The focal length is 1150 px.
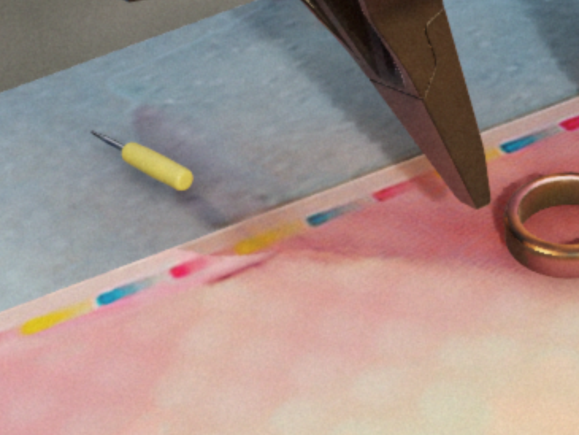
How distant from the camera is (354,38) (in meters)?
0.26

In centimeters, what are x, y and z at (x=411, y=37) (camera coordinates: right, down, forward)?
(2.5, -3.7, 23.6)

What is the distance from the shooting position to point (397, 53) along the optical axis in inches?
9.29

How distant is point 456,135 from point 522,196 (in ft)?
0.16

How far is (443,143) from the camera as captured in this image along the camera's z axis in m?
0.25

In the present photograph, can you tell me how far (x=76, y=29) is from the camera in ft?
5.83

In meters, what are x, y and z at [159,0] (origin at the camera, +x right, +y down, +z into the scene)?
(-0.198, -0.332, 1.806)

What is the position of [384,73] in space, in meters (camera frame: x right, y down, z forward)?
(0.021, -0.032, 0.256)

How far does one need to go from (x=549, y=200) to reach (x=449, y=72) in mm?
71

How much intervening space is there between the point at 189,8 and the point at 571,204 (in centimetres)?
152.3

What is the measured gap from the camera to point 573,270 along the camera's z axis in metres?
0.28

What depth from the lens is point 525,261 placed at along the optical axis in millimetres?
283

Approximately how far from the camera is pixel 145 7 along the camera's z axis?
5.898 ft

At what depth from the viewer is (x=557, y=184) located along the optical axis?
29.7 centimetres

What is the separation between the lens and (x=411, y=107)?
253 millimetres
